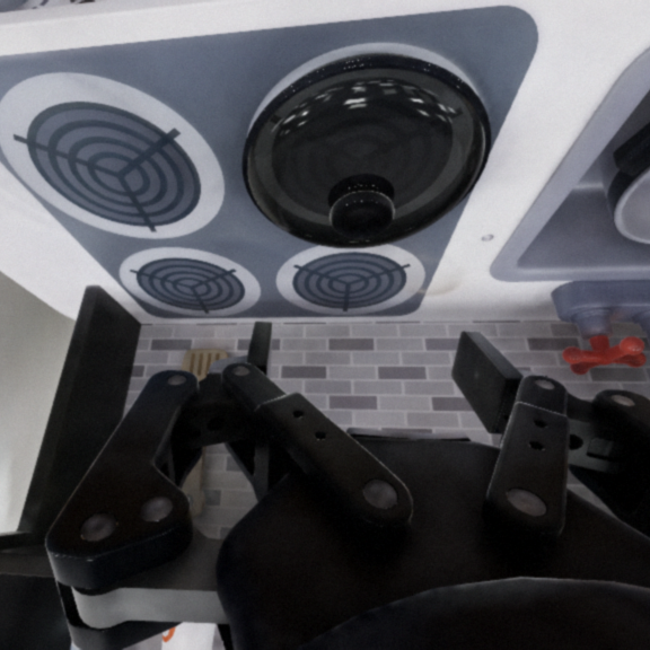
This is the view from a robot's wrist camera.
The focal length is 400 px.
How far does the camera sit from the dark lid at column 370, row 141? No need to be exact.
about 17 centimetres
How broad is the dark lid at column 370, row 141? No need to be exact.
about 11 centimetres
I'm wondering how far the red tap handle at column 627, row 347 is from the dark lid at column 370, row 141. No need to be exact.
about 24 centimetres
